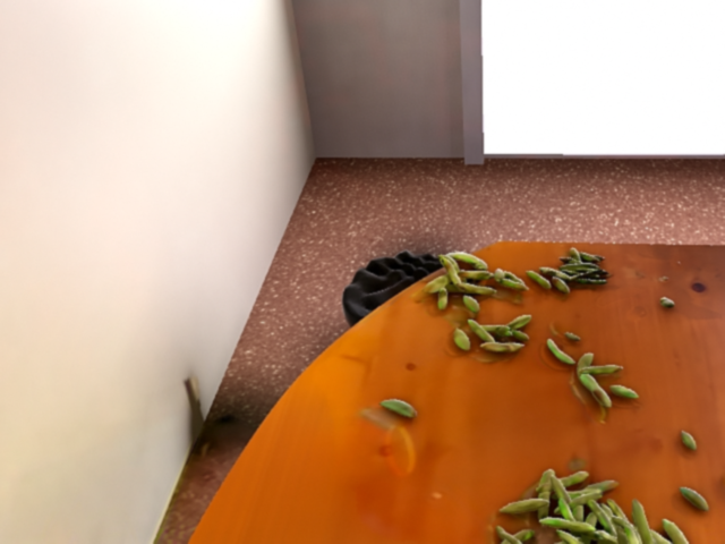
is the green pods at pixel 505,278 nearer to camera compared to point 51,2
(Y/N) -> Y
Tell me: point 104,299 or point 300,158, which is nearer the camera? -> Point 104,299
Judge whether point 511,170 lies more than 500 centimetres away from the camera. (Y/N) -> N
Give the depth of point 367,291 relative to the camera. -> ~197 centimetres
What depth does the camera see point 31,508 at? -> ~123 centimetres
